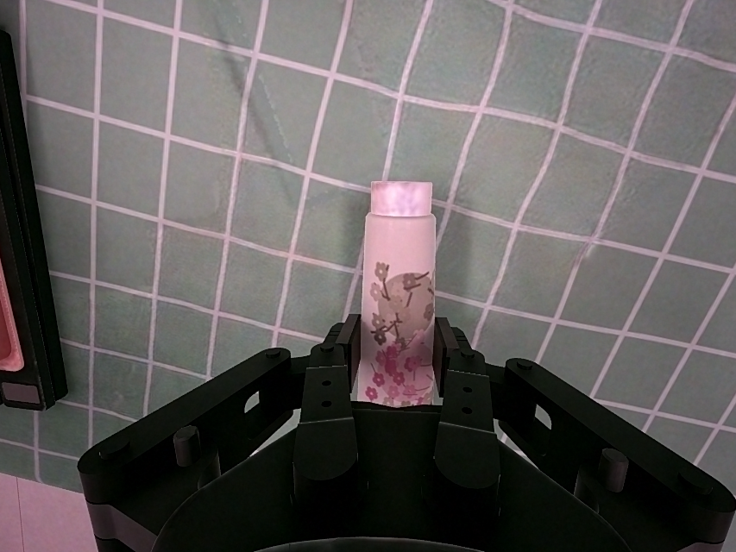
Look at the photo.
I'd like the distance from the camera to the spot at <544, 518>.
2.1 inches
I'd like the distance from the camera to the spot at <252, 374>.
3.9 inches
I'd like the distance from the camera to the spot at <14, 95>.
7.0 inches
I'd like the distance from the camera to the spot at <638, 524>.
2.3 inches
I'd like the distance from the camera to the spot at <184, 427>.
3.1 inches
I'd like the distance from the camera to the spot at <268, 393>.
4.3 inches
